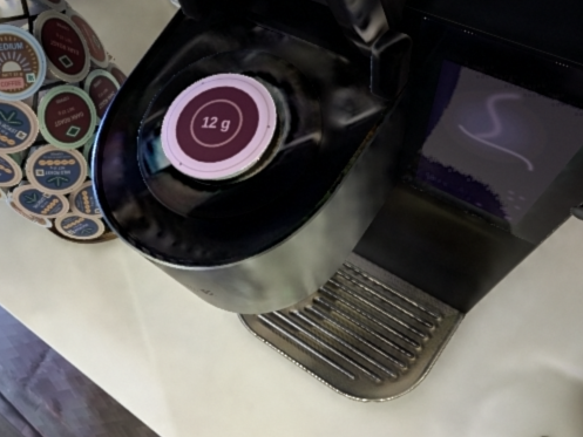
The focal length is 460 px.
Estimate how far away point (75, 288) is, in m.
0.543
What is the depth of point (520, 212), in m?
0.217
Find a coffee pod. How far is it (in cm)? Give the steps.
Pixel: (9, 77)
Endpoints: (8, 23), (8, 100)
Apparent size = 100 - 23 = 77 px
Physical size ≈ 5.1 cm
Depth = focal length * physical size / apparent size = 460 * 5.1 / 77 = 30.5 cm
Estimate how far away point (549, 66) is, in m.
0.142
